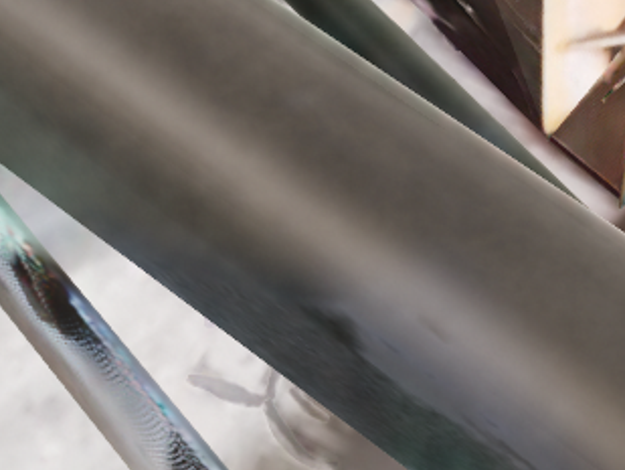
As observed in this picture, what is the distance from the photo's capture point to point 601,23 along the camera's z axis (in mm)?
1663

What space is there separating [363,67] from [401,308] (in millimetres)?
140

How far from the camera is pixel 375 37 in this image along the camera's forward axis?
2.928 feet

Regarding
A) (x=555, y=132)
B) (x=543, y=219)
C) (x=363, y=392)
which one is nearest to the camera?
(x=543, y=219)

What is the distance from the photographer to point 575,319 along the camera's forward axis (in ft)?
1.896

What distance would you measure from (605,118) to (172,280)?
1.230 m

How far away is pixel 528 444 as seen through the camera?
23.11 inches

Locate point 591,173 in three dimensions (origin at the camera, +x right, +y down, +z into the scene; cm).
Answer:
(40.5, -8.9, 174.5)

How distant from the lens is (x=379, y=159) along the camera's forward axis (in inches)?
23.93

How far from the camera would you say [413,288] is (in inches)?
23.32

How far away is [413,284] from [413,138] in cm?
7.9

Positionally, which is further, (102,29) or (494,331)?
(102,29)

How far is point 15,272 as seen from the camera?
73.8cm

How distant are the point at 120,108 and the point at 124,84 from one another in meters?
0.013

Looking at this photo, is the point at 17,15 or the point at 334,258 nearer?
the point at 334,258

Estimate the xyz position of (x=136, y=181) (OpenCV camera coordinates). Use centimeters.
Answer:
(-9.6, -2.9, 64.9)

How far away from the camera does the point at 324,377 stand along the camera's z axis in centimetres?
66.4

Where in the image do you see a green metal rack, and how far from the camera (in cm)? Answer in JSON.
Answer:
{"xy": [87, 365], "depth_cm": 71.2}
